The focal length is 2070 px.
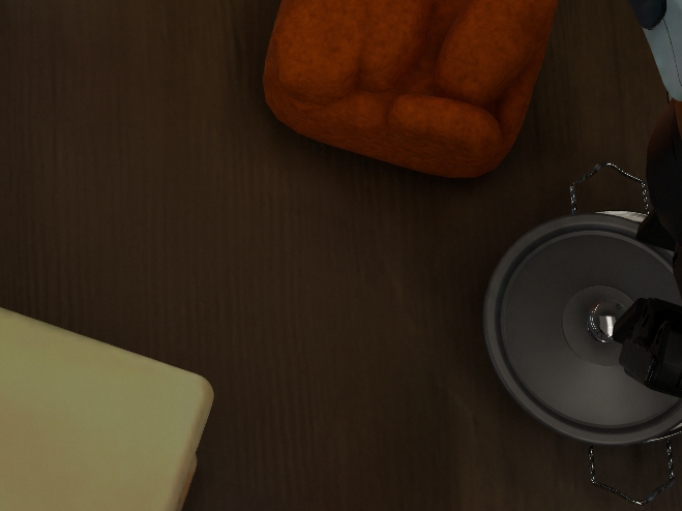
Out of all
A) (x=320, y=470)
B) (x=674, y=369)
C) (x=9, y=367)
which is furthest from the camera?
(x=320, y=470)

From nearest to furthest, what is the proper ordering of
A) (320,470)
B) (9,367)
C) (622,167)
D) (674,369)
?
1. (674,369)
2. (9,367)
3. (320,470)
4. (622,167)

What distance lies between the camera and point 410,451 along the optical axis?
2.790 feet

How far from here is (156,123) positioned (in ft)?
2.897

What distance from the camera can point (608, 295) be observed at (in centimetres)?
84.4

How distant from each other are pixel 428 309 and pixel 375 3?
13.0cm

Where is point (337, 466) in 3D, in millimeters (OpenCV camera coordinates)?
(-1, 86, 845)

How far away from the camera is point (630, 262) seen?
2.801 ft

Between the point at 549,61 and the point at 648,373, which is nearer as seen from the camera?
the point at 648,373

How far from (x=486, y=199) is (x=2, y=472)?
27.0 centimetres

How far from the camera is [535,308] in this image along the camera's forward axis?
33.02 inches

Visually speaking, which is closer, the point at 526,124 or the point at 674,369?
the point at 674,369

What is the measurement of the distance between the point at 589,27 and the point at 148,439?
0.313 m

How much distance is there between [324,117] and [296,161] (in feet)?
0.125

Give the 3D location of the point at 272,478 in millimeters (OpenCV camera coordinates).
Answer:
(-28, 91, 840)

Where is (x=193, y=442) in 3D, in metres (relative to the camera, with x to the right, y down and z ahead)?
(-0.052, 0.066, 0.727)

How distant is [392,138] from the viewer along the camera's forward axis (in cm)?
85.1

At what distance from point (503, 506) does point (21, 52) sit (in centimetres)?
28.1

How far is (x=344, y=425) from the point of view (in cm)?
85.1

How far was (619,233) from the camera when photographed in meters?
0.858

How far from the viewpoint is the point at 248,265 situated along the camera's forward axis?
0.868m

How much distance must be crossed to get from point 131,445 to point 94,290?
0.145 m

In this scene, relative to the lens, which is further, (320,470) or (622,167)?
(622,167)
